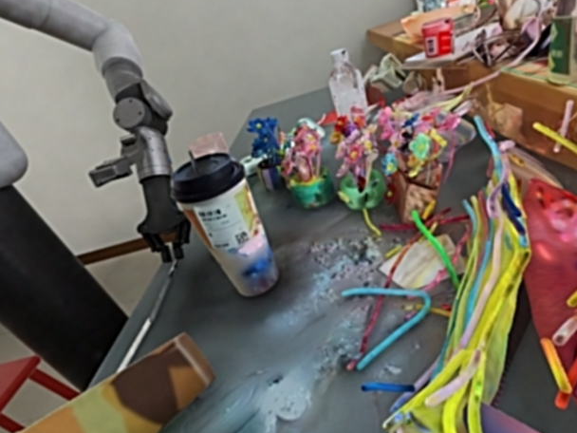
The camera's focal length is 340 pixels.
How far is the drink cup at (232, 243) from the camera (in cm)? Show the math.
True span ≈ 6.9 cm
Edge pixels: (210, 252), (263, 231)
Span in pixels = √((263 − 210)² + (252 − 231)²) = 57 px
Distance = focal length × true span / span in pixels = 340 × 6.9 / 57 = 41.2 cm
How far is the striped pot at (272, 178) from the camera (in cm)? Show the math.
True span ≈ 15.3 cm
Edge pixels: (261, 119), (272, 192)
Span in pixels = √((272 − 261)² + (192 − 119)²) = 74 px
Distance = focal length × true span / span in pixels = 340 × 15.3 / 74 = 70.3 cm
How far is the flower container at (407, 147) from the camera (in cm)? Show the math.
True span ≈ 7.8 cm
Edge pixels: (381, 167), (440, 162)
Span in pixels = √((440 − 381)² + (167 − 162)²) = 59 px
Distance = focal length × true span / span in pixels = 340 × 7.8 / 59 = 44.9 cm
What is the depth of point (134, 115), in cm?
58.9
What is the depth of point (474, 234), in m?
0.373
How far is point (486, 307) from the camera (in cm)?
26.0
